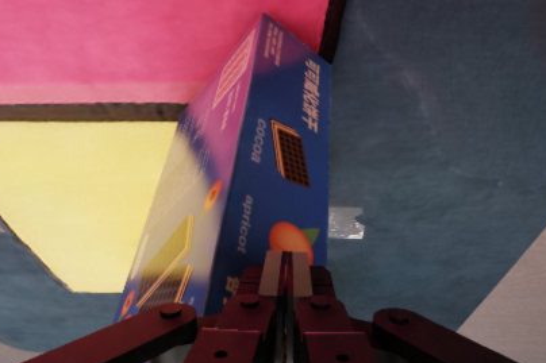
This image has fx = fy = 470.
Operator: lateral offset of the spot at (x=45, y=78) from the gripper fingers?
Robot: left by 158 mm
Operator: What's the approach distance from the fingertips to the spot at (x=45, y=78)?
Robot: 167 mm
Operator: In camera terms, does the TCP go up or down to point at the spot at (x=45, y=78)?
Robot: up
